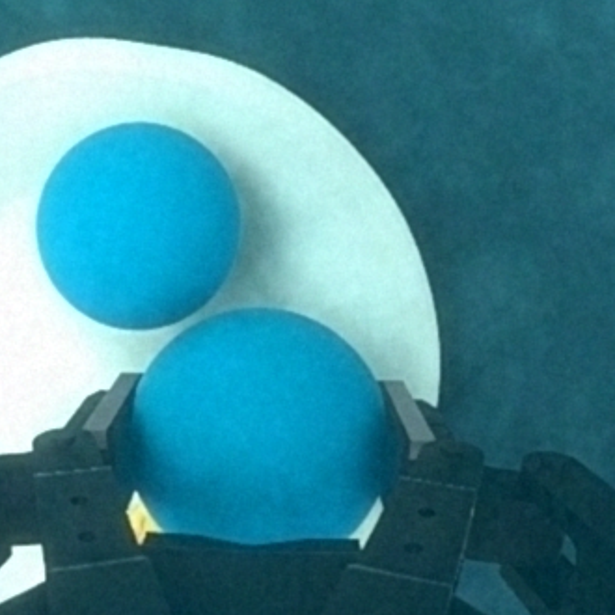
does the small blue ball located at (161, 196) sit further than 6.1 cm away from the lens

Yes.

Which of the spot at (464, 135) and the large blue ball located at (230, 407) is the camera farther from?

The spot at (464, 135).

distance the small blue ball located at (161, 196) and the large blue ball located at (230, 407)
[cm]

Approx. 4.5 cm.

